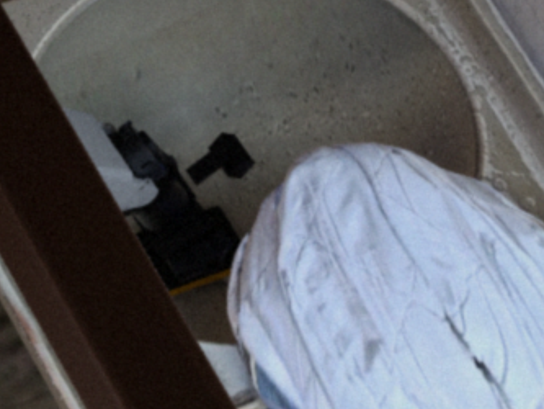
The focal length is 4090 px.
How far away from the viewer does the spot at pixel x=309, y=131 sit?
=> 14.5 ft.
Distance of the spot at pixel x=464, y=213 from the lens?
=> 13.2 ft.
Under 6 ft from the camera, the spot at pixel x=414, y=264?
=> No.
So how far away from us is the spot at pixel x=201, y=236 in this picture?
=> 14.4 ft.
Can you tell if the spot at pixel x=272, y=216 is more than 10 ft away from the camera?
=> Yes.
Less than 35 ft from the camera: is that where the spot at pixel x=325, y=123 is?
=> Yes.
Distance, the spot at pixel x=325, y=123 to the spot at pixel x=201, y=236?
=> 0.6 ft.
